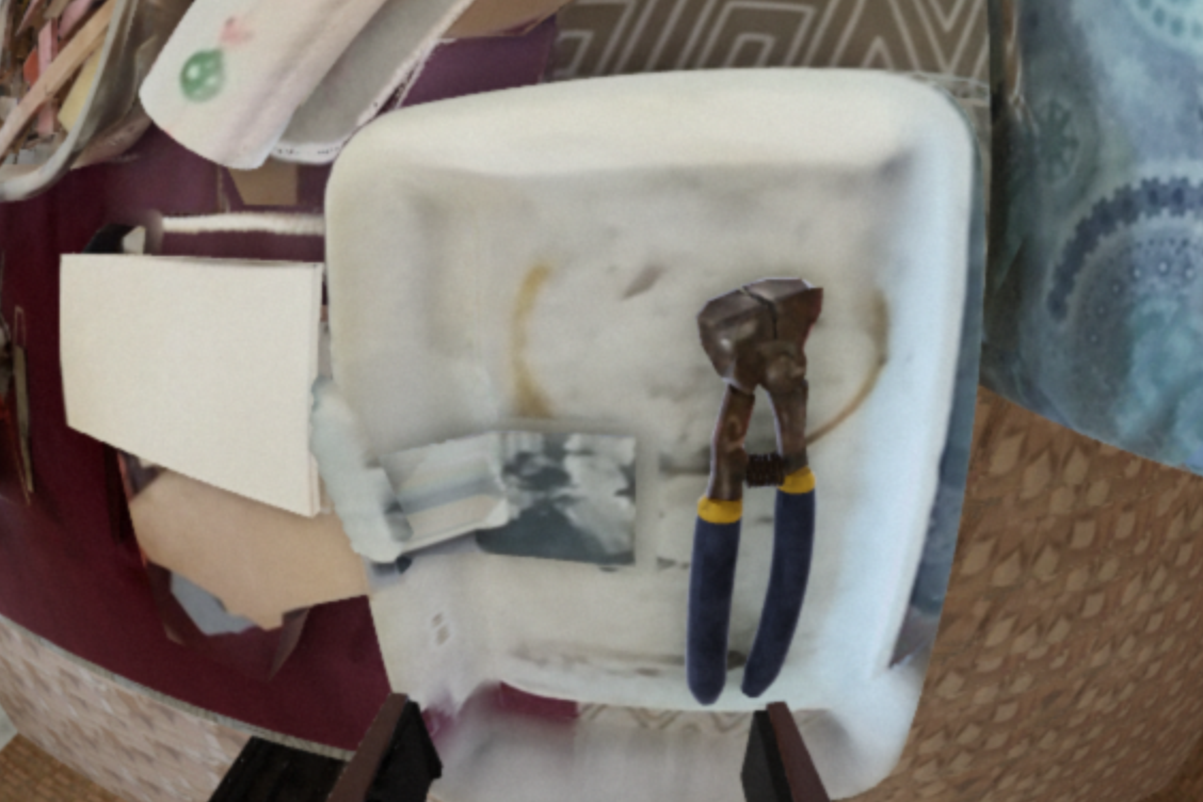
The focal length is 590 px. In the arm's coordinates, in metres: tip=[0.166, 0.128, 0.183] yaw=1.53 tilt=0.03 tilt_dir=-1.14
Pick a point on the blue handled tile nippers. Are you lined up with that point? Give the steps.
Blue handled tile nippers: at (771, 357)
Spot straight below the gripper: (610, 489)
Error right in the image ≈ 0.061 m
Error up in the image ≈ 0.063 m
Image right, in the arm's axes = (cos(yaw), sin(yaw)) = (cos(1.53), sin(1.53)) = (0.041, 0.999)
Image up, in the arm's axes = (-sin(yaw), cos(yaw)) = (-0.999, 0.041)
Move = error right × image right + error up × image up = 0.061 × (0.041, 0.999) + 0.063 × (-0.999, 0.041) = (-0.060, 0.064) m
Target = tip + move = (0.166, 0.128) + (-0.060, 0.064) = (0.106, 0.192) m
Length of the move = √((-0.060)² + 0.064²) = 0.088 m
Lined up (within 0.02 m)? 0.088 ≥ 0.02, so no
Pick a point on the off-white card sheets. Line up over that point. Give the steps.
Off-white card sheets: at (167, 376)
Spot straight below the gripper: (610, 489)
Error right in the image ≈ -0.188 m
Error up in the image ≈ 0.055 m
Image right, in the arm's axes = (cos(yaw), sin(yaw)) = (cos(1.53), sin(1.53)) = (0.041, 0.999)
Image up, in the arm's axes = (-sin(yaw), cos(yaw)) = (-0.999, 0.041)
Move = error right × image right + error up × image up = -0.188 × (0.041, 0.999) + 0.055 × (-0.999, 0.041) = (-0.063, -0.186) m
Target = tip + move = (0.166, 0.128) + (-0.063, -0.186) = (0.103, -0.058) m
Length of the move = √((-0.063)² + (-0.186)²) = 0.196 m
Lined up before the move (within 0.02 m)? 0.196 ≥ 0.02, so no
